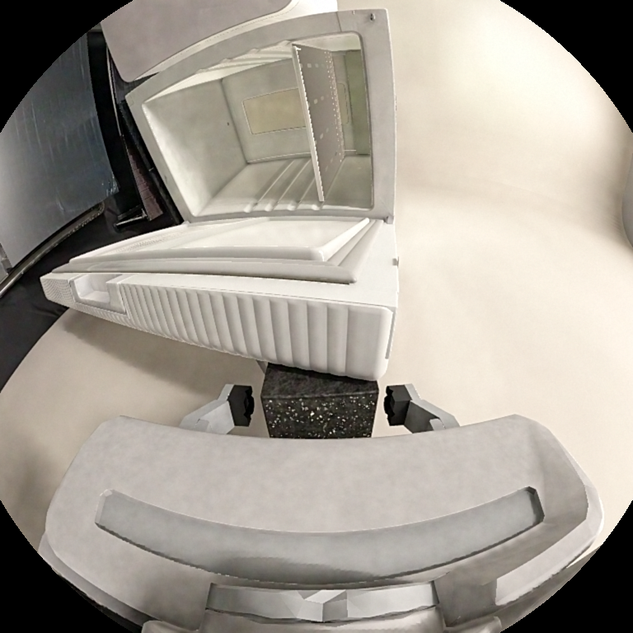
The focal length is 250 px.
how much do we shift the wrist sideways to center the fingers on the white incubator located at (307, 121)
[m]
0.015 meters to the left
How should the TCP move vertically in its camera image, up or down, to point straight at the white incubator located at (307, 121)?
[A] down [B] up
B
Horizontal and vertical move so the jaws point at pixel (90, 307)?
[A] 0.192 meters to the left, then 0.043 meters down [B] 0.192 meters to the left, then 0.043 meters up [C] 0.192 meters to the right, then 0.043 meters down [D] 0.192 meters to the right, then 0.043 meters up
B
To point directly at pixel (585, 310), which way does the arm need to shift in the wrist camera view, upward or downward?
[A] up [B] down
A
How far does the TCP still need to travel forward to reach the level of the white incubator located at (307, 121)?
[A] 0.243 meters [B] 0.413 meters
A
Along the approach direction, how far is pixel (90, 307) past the fingertips?
[A] 0.019 meters [B] 0.032 meters [C] 0.053 meters [D] 0.011 meters
B
Determine if the end effector, advanced 0.3 meters along its pointing direction, would still be short of pixel (70, 344).
[A] Yes [B] No
B
how far forward along the gripper's pointing direction is pixel (585, 310) relative to the finger tips
[A] 0.072 meters [B] 0.030 meters [C] 0.046 meters [D] 0.111 meters
D
